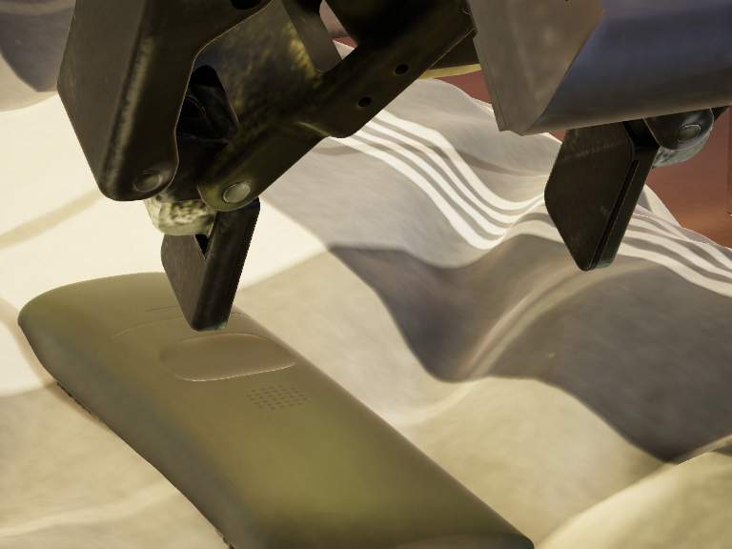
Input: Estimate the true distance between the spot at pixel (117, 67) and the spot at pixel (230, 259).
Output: 0.060 meters.
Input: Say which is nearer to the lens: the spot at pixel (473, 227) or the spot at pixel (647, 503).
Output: The spot at pixel (647, 503).
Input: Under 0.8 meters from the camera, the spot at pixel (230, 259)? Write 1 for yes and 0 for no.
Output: 1
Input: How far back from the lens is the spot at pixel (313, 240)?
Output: 0.731 meters.
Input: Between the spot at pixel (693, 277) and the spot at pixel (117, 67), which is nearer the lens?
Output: The spot at pixel (117, 67).
